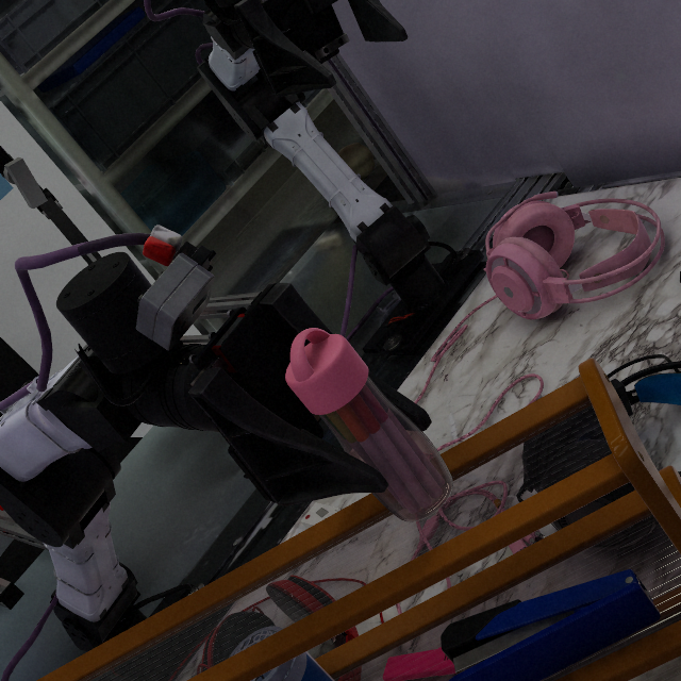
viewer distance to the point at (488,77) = 1.62 m
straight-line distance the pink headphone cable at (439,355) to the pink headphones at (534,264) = 0.20 m
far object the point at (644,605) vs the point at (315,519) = the point at (315,519)
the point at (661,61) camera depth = 1.40 m
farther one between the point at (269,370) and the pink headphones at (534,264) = the pink headphones at (534,264)
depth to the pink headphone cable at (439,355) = 1.46 m
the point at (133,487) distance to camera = 1.72 m
